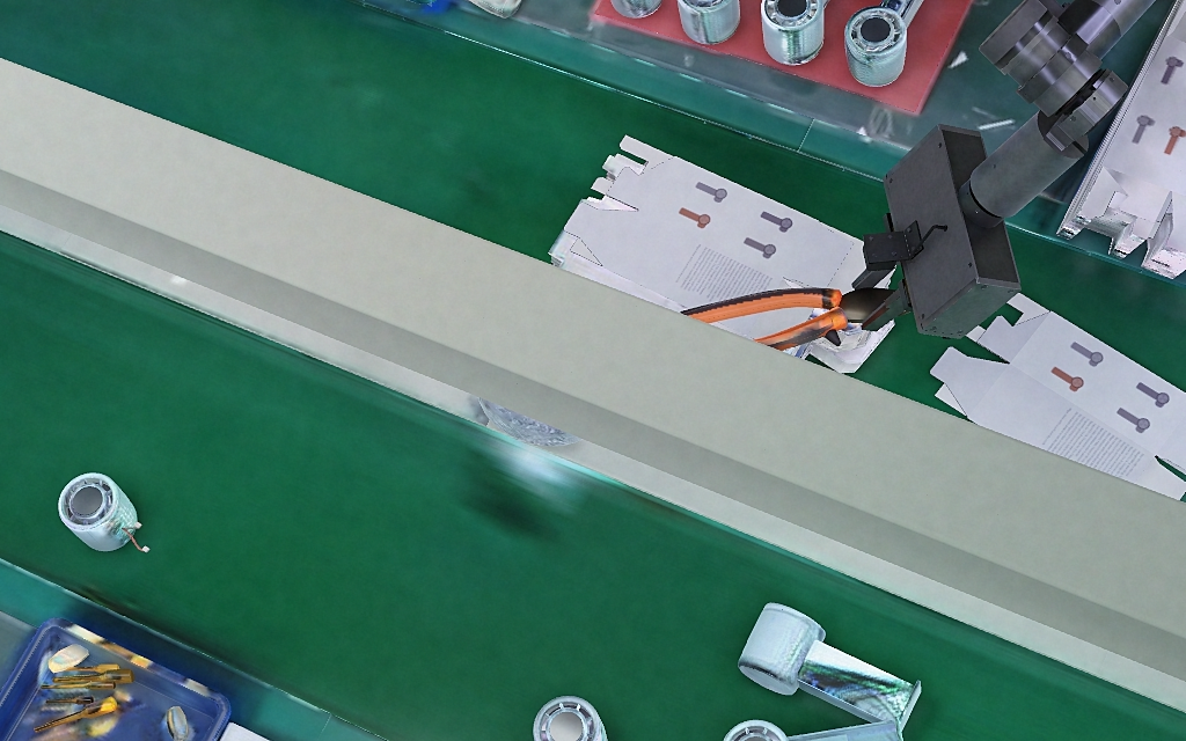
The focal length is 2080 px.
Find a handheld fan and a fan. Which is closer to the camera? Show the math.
Handheld fan: at (865, 35), depth ≈ 201.1 cm
Fan: at (804, 657), depth ≈ 178.0 cm
Comparison: 178.0 < 201.1
Closer: fan
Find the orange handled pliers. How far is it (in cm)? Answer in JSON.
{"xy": [842, 312], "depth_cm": 178.6}
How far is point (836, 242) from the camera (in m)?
1.91
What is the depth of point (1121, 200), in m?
1.91
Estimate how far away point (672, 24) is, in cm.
212.6
